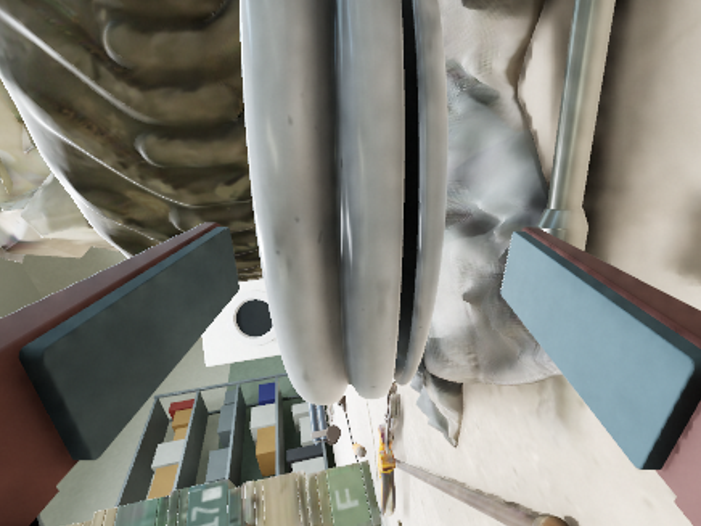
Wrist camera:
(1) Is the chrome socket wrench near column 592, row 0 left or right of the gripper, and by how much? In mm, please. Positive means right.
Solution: +61
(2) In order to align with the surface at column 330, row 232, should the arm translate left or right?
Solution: left
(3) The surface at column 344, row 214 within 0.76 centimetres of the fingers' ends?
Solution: no
